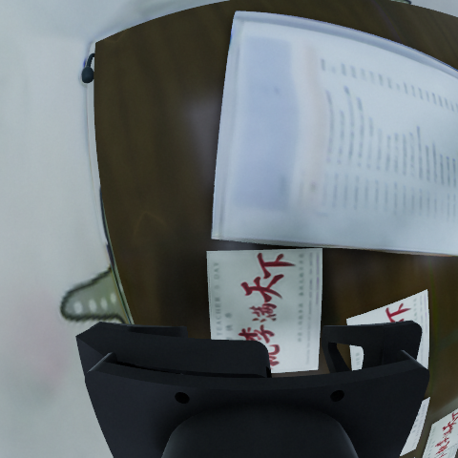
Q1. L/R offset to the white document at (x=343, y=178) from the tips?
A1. Right: 7.2 centimetres.

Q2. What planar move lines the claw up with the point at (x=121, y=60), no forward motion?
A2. Left: 13.1 centimetres / up: 23.8 centimetres.

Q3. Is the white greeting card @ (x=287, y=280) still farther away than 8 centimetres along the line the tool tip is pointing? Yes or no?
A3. No.

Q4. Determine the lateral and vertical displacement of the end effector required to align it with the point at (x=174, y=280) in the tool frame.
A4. Left: 6.4 centimetres / up: 3.0 centimetres.

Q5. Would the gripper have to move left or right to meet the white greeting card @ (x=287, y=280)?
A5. Right.

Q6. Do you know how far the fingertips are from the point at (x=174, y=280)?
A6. 8.0 centimetres.

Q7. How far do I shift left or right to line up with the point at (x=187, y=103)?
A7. Left: 5.7 centimetres.

